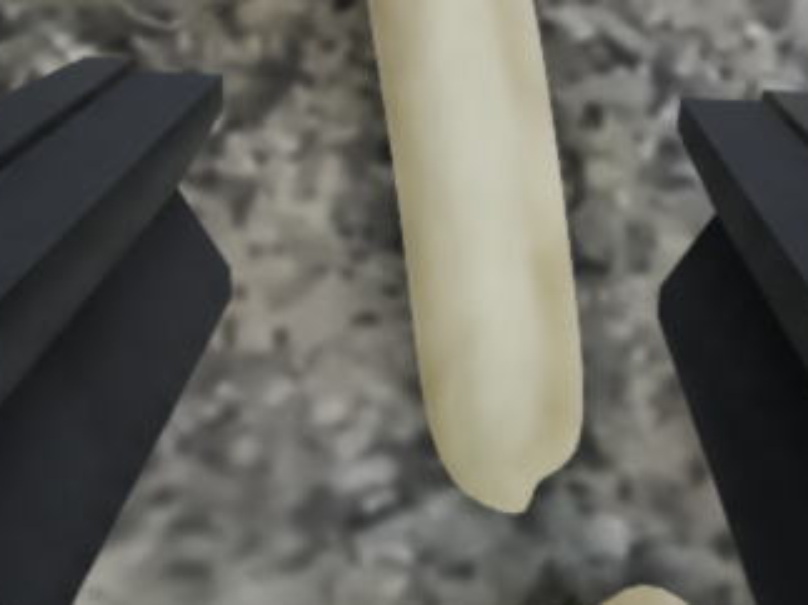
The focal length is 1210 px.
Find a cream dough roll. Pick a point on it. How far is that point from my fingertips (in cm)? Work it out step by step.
Where the fingertips would meet: at (450, 197), depth ≈ 11.2 cm
Cream dough roll: at (506, 236), depth ≈ 17.9 cm
Ahead = object depth − fingertip depth = 17.9 − 11.2 = 6.7 cm
Right of the fingertips ≈ 0.4 cm
Down from the fingertips ≈ -0.2 cm
Distance = √(ahead² + right² + down²) = √(6.7² + 0.4² + (-0.2)²) = 6.7 cm
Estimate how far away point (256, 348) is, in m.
0.20
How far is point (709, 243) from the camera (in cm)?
11.0
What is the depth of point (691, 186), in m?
0.21
